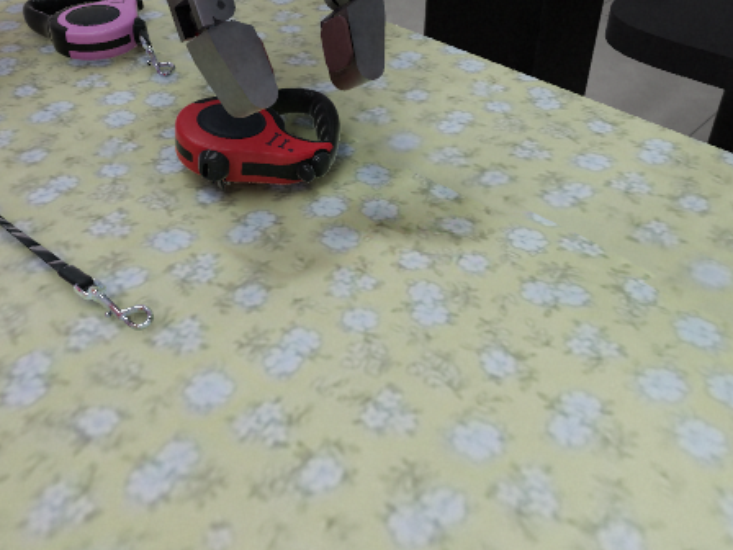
At what distance from the camera does point 259,356 appear?
Its depth is about 16.8 inches.
Which is nearer in depth, point 95,367 or point 179,172?
Point 95,367 is in front.
What's the spatial distance between point 179,172 and point 445,148?
~7.5 inches
Need the closer of point 4,522 and point 445,148 to the camera.
It looks like point 4,522 is nearer.
What depth would a depth sensor at the camera report for point 30,360?
The camera is 16.6 inches from point 30,360.
